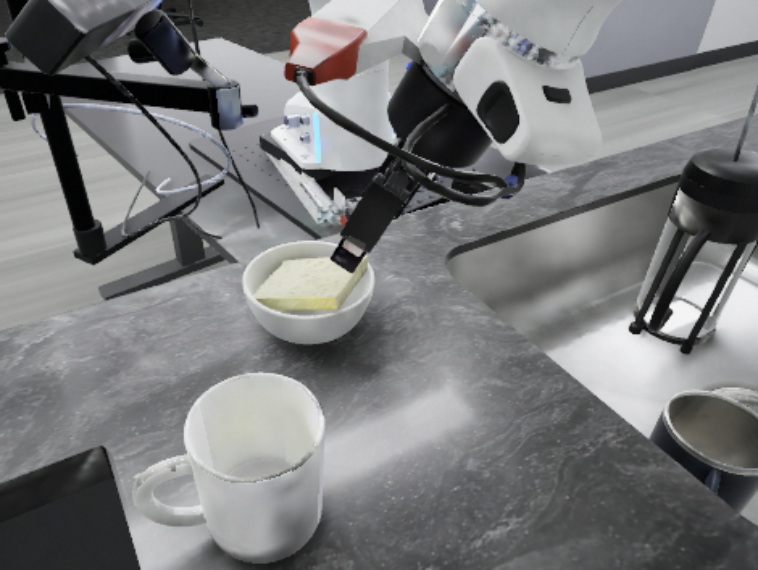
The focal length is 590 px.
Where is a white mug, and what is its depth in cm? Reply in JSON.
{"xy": [245, 456], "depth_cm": 41.2}
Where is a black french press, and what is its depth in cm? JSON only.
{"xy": [695, 299], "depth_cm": 68.9}
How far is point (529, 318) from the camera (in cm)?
77.0
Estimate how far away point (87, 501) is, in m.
0.605
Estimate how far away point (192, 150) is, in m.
1.103
